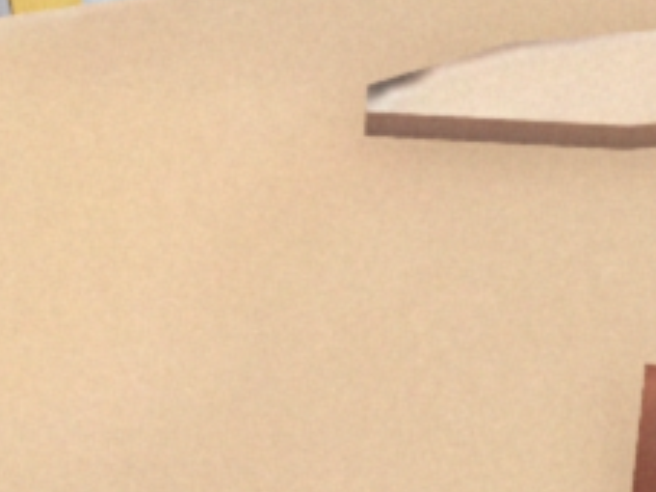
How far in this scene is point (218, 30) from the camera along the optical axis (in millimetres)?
627

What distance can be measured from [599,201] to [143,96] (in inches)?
2.24

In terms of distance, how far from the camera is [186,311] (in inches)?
23.38

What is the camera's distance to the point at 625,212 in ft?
1.989

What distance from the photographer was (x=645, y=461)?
573 mm

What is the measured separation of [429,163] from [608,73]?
2.5 centimetres

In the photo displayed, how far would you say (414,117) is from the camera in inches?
24.08

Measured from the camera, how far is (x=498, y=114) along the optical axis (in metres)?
0.612

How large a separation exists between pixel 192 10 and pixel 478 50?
0.117ft

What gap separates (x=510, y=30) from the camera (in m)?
0.628

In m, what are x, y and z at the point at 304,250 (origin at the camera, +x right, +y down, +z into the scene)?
(-0.003, 0.001, 0.601)

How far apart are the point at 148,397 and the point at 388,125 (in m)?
0.051

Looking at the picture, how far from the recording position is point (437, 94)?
614mm

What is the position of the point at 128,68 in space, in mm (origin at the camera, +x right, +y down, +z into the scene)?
(-24, -22, 622)
